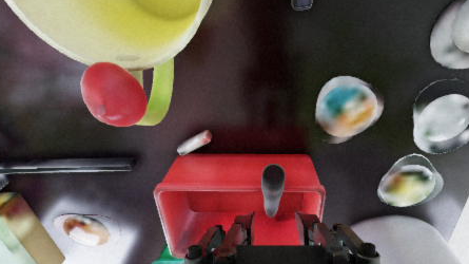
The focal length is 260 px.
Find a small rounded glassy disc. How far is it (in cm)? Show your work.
Location: (413, 170)
Endpoints: (385, 203), (432, 165)
Size in the image = sqrt((432 - 385)^2 + (203 - 165)^2) = 60 px
Actual size: about 6.3 cm
Depth = focal length * actual size / size in the image = 260 * 6.3 / 60 = 27.3 cm
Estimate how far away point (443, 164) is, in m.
0.275
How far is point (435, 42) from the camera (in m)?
0.212
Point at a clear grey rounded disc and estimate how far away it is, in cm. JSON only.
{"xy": [438, 112], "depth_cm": 24.0}
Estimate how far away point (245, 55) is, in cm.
22.0
